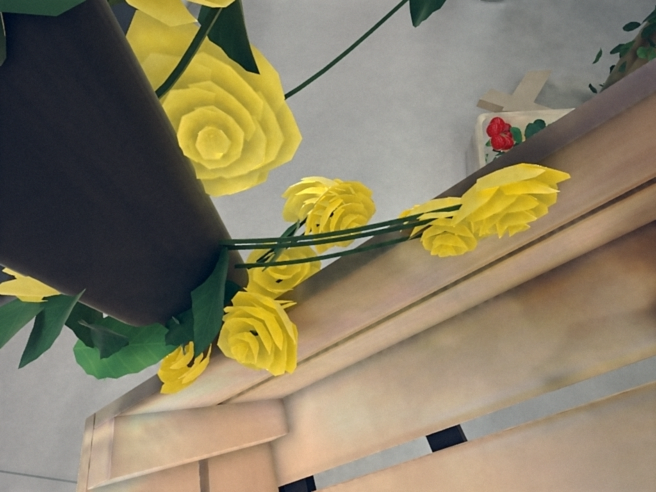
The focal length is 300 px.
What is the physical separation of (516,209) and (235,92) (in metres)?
0.076

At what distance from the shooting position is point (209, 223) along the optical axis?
80 millimetres

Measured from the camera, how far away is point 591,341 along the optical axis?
16.1cm

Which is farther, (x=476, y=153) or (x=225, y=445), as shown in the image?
(x=476, y=153)

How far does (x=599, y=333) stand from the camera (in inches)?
6.32

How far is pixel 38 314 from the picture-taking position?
79 millimetres

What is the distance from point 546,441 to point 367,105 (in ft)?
3.619

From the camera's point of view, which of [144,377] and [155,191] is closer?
[155,191]

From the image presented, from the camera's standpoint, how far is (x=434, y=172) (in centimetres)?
92.0

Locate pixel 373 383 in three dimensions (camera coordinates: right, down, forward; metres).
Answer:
(0.033, 0.100, 0.216)

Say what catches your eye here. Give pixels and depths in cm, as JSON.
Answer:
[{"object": "yellow flower garland", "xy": [491, 213], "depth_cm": 7.4}]

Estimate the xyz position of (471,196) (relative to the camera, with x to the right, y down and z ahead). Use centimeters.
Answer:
(3.7, -1.3, 7.7)

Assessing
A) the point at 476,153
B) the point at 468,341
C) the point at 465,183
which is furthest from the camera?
the point at 476,153

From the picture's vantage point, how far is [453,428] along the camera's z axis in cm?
18.9

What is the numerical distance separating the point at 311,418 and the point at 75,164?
0.240 metres

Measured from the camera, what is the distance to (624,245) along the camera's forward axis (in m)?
0.167

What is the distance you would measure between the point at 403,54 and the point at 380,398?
141.9cm

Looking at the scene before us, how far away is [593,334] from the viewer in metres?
0.162
